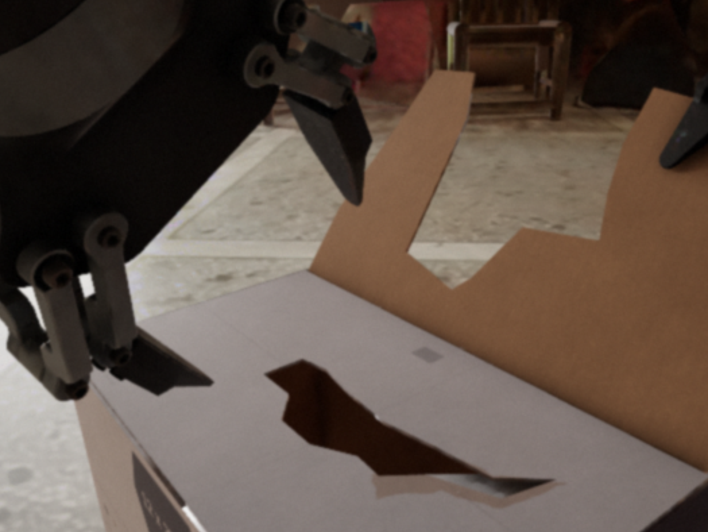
(1) Is the wooden chair at [554, 31] more than 300 centimetres from where the picture was taken?
Solution: No.
(2) distance camera the spot at [113, 390]
I need it in centimetres.
Solution: The spot at [113, 390] is at a depth of 33.7 centimetres.
(3) Work out how far the spot at [457, 150] is from the camera's viewpoint. I need it in centimetres.
Solution: The picture puts the spot at [457, 150] at a depth of 173.2 centimetres.
(4) What's the length of the vector from the spot at [565, 380] to the wooden chair at [554, 31] in centimetres?
Solution: Going straight from the spot at [565, 380] to the wooden chair at [554, 31] covers 172.2 centimetres.
(5) whats closer to the camera the spot at [541, 369] or the spot at [349, 51]
Solution: Comparing how far the spot at [541, 369] and the spot at [349, 51] are from the camera, the nearer is the spot at [349, 51].
(6) Depth to the spot at [565, 380], please. I need it in centimetres.
Solution: Seen from the camera, the spot at [565, 380] lies at a depth of 30.8 centimetres.
